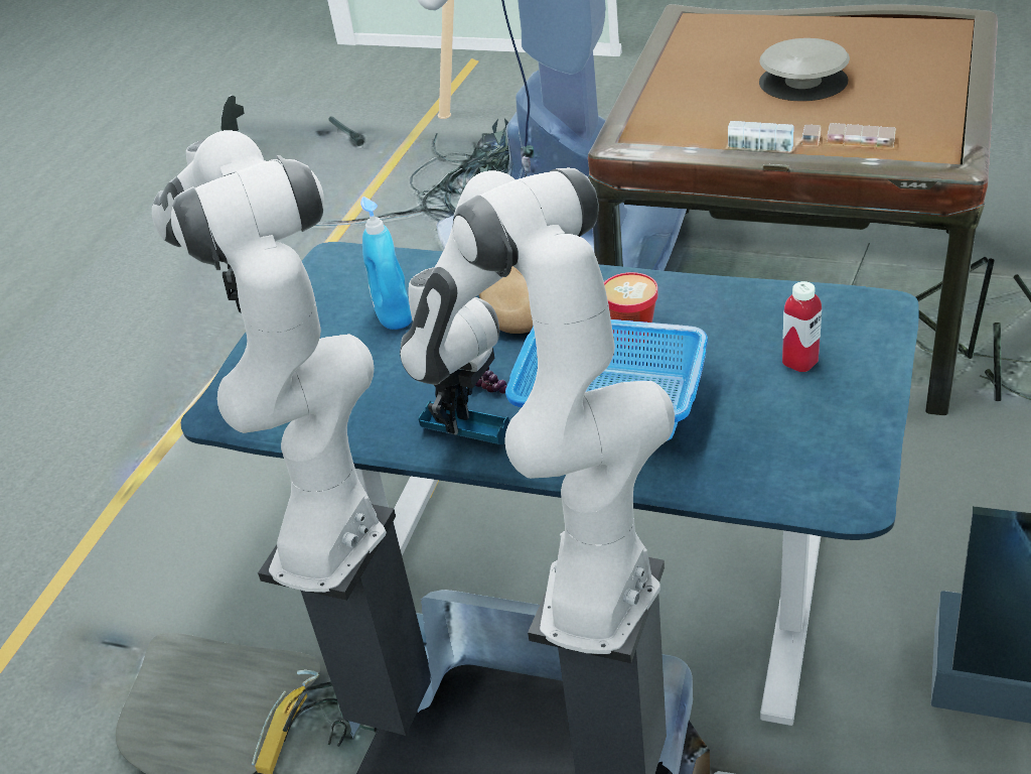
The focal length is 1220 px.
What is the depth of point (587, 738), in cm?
221.6
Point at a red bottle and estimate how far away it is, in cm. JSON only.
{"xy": [798, 312], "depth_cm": 230.4}
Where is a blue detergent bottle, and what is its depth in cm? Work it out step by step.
Position in the image: (391, 302)
Edge pixels: (377, 233), (396, 329)
Apparent size = sqrt((396 - 377)^2 + (329 - 233)^2) = 98 px
Actual size: about 21.8 cm
Distance = focal length * actual size / apparent size = 1220 * 21.8 / 98 = 271.4 cm
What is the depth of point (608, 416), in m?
1.761
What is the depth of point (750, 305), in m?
2.574
